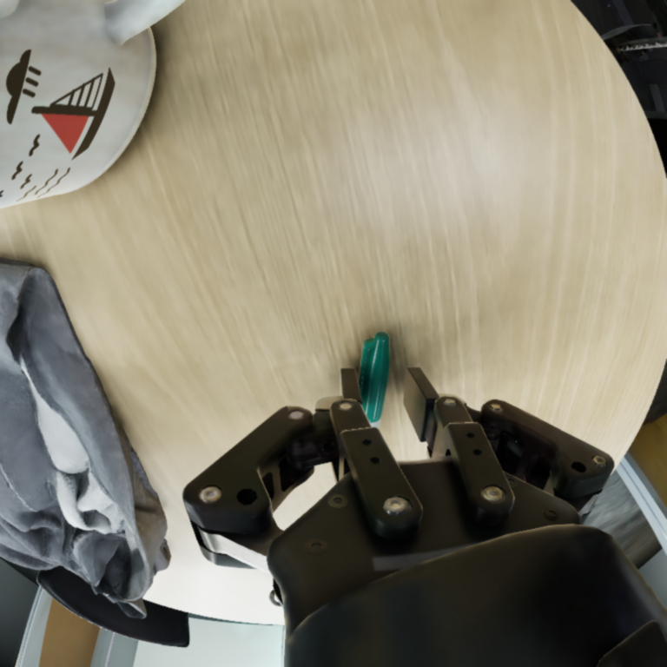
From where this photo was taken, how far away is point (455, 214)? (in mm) roughly 135 mm
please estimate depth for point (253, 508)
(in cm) roughly 7.4 cm
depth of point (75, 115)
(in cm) roughly 6.6 cm
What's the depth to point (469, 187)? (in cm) roughly 12.8 cm
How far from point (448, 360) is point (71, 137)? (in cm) roughly 19.3 cm
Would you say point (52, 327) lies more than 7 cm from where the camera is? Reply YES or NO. YES
